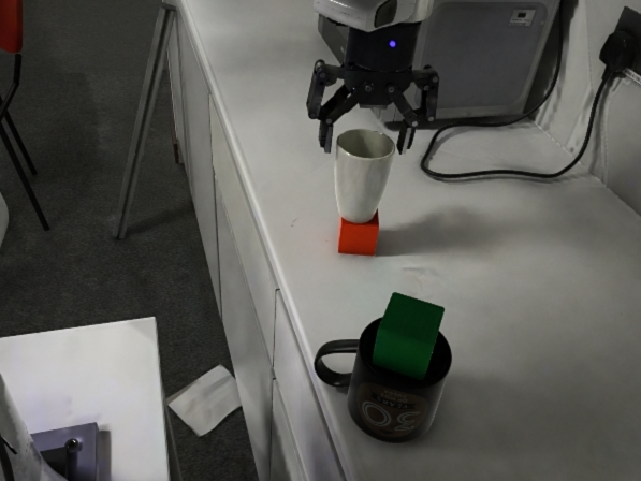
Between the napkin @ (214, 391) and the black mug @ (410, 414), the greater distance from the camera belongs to the napkin.
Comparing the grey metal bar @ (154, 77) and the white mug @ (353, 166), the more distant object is the grey metal bar.
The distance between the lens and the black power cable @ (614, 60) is 870 mm.
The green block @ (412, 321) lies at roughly 495 mm from the camera.
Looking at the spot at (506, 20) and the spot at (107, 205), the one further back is the spot at (107, 205).
